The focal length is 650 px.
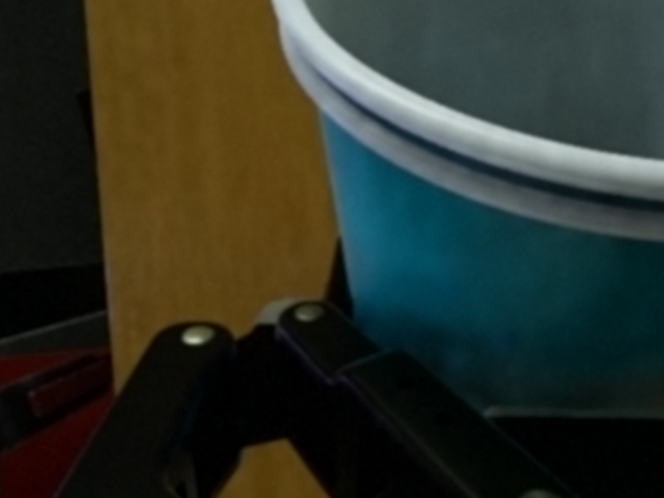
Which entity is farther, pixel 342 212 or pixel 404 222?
pixel 342 212

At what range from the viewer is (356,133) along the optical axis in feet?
0.25

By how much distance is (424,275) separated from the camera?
0.298 ft

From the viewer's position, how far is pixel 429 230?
0.271ft

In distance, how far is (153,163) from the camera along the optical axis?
261 mm

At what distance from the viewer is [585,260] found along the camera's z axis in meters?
0.07

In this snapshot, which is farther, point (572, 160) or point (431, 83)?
point (431, 83)

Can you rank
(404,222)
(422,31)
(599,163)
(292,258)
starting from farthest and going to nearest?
(292,258), (422,31), (404,222), (599,163)

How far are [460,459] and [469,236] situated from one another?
1.07 inches

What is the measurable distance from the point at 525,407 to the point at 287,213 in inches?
6.65

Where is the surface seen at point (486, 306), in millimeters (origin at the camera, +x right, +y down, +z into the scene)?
(21, 8, 87)

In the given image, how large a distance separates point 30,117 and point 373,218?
3.477 feet

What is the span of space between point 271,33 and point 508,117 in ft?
0.43

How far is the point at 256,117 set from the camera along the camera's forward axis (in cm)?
25.7

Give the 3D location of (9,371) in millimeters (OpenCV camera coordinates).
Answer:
(-477, 181, 1042)

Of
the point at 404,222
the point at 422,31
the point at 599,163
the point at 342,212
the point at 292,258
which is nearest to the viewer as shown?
the point at 599,163

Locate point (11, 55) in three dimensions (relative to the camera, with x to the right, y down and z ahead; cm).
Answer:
(-48.0, -29.3, 102.9)

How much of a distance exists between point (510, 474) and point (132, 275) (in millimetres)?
211

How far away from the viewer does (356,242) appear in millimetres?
106

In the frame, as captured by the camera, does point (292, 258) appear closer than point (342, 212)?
No

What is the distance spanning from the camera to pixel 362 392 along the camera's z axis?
3.66 inches

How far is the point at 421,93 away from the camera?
144 mm

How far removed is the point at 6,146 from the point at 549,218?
1105 millimetres
